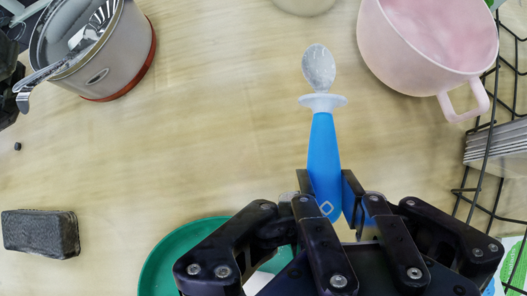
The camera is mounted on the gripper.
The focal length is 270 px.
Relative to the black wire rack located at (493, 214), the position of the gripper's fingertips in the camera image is higher.
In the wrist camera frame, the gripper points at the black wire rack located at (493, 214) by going down.
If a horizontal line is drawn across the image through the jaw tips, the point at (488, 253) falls below it.
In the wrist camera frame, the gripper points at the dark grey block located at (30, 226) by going down.
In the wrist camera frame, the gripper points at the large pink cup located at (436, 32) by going up.
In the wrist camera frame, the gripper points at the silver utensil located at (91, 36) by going up.
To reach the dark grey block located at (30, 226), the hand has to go left.
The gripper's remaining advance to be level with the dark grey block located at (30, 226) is 13 mm.
